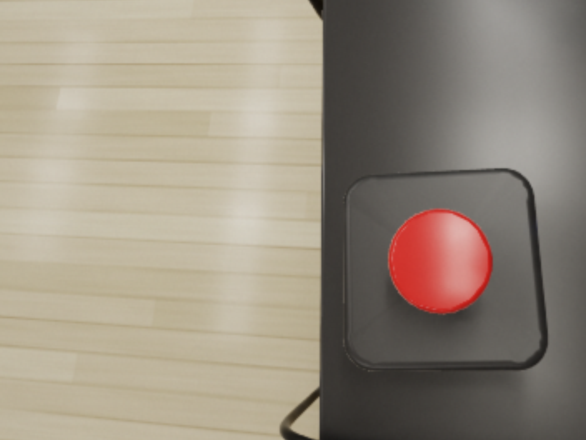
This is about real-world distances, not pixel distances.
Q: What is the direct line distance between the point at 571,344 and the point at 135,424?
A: About 102.6cm
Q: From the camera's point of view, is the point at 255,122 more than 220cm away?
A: No
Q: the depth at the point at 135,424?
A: About 113.6cm
